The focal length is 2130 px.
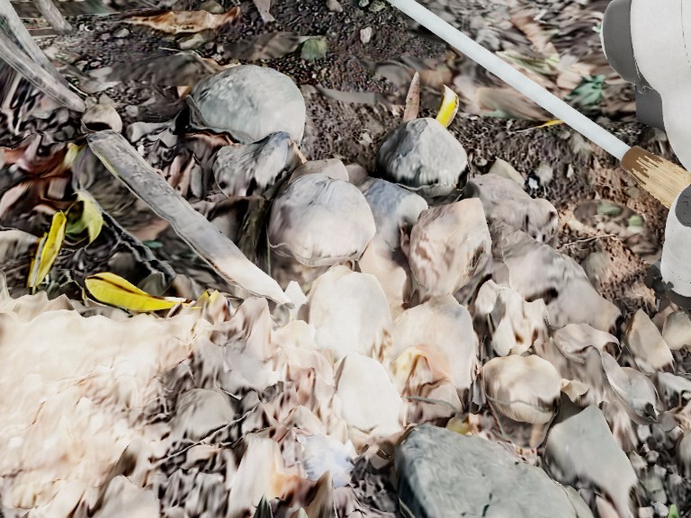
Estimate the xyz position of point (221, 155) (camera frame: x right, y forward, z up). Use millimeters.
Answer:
(-183, 3144, 153)

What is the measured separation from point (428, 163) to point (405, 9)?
0.377 m

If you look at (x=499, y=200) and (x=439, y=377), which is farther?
(x=499, y=200)

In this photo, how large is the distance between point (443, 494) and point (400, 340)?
344 millimetres

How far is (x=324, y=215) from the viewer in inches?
118.05

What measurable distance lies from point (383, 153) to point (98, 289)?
48.9 cm

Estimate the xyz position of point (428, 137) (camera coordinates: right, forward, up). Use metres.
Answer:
(0.124, 3.162, 0.181)

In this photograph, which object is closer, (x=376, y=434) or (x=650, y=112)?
(x=376, y=434)

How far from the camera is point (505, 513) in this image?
2711 mm

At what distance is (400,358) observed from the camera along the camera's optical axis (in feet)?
9.649

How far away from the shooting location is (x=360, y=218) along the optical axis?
9.914 ft

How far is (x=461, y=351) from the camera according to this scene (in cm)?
295.1

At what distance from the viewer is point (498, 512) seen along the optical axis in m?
2.706

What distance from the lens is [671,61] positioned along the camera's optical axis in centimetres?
253.5

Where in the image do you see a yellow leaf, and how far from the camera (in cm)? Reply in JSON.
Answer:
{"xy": [114, 288], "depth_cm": 299.8}

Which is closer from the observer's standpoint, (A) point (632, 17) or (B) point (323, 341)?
(A) point (632, 17)

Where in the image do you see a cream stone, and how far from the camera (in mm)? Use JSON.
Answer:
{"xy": [536, 400], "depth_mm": 2876}

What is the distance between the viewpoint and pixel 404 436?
8.999 feet

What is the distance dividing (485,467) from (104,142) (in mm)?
792

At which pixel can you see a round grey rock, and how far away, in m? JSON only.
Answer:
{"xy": [258, 115], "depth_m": 3.168}
